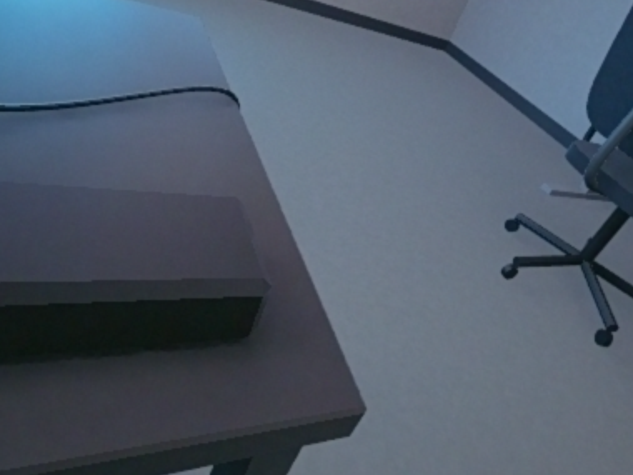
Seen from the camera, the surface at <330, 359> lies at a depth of 22 centimetres.
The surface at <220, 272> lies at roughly 19 centimetres from the camera.
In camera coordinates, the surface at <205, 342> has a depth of 20 centimetres.
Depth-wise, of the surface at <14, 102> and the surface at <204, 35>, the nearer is the surface at <14, 102>.
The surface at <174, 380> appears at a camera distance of 19 centimetres.
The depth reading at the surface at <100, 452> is 16 centimetres.
